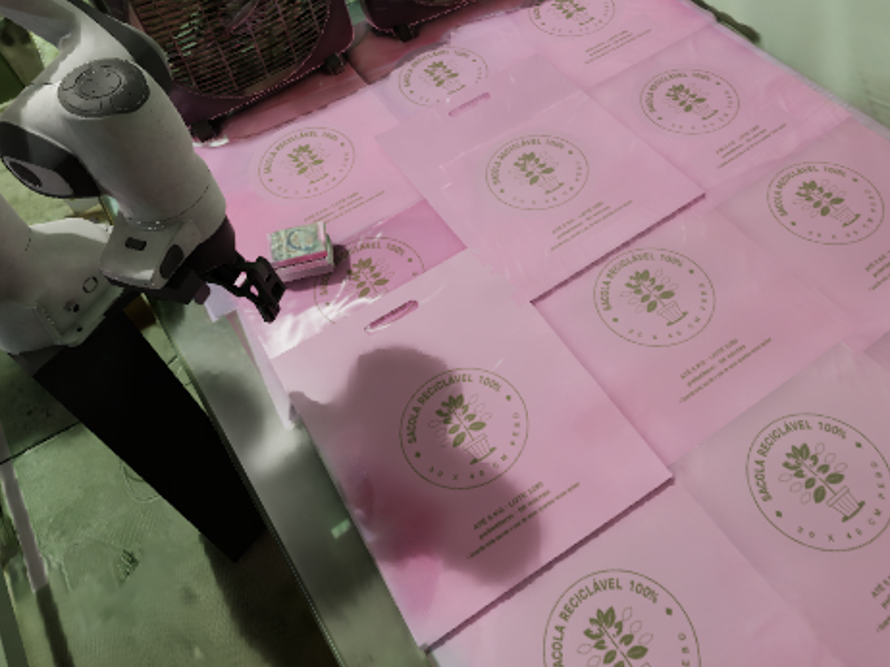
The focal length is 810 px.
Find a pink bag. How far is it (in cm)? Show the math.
Pixel: (438, 492)
Opposite edges: (345, 505), (568, 350)
Span in pixels = √((568 − 345)² + (505 − 350)²) = 272 px
True span ≈ 32.0 cm
Depth = focal length × true span / span in pixels = 810 × 32.0 / 272 = 95.3 cm
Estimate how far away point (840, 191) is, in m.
1.15
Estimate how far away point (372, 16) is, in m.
1.44
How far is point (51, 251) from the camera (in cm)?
106.8
